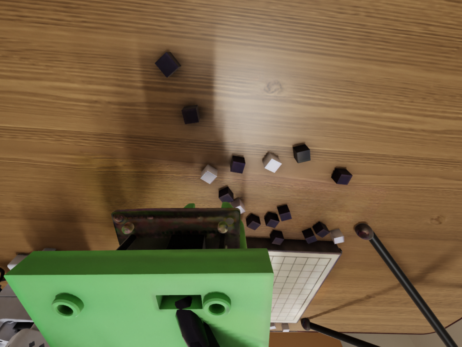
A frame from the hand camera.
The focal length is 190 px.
By how much, and which way, is the white cube located at (x=273, y=160) off to the side of the gripper? Report lengths in centimetres. Number only. Positive means right. 5
Determine if the end effector, advanced 7 cm along its pointing direction, would still be short of the spot at pixel (x=340, y=315). Answer yes or no. No.
Camera view: the black cube located at (x=190, y=113) left or right of the gripper? left
